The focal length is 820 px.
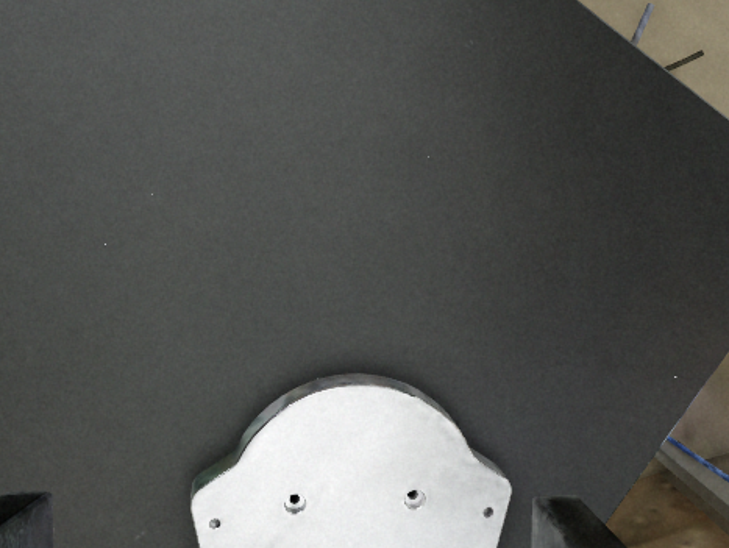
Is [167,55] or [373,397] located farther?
[373,397]

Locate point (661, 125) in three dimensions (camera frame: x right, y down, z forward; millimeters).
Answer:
(175, -87, 485)

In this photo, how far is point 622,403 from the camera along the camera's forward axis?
1.707 feet

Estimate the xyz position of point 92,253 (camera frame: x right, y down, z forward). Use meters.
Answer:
(-0.148, -0.011, 0.450)

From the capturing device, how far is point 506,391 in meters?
0.506

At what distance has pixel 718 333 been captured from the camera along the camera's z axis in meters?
0.520

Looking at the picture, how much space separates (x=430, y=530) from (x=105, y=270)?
0.794ft

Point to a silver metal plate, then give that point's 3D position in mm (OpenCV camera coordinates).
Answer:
[295, 491], at (-39, 125, 477)

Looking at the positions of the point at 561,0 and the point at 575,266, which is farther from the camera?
the point at 575,266

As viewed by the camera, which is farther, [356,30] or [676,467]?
[676,467]

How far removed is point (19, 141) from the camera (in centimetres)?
43.2

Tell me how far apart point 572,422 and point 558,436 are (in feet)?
0.041

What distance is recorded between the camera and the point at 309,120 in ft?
1.486

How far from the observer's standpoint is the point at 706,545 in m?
1.212

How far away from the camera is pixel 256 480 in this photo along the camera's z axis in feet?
1.547

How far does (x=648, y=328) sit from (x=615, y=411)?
0.056 meters

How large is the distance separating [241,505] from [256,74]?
0.242 metres

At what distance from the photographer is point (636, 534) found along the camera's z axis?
1273 millimetres
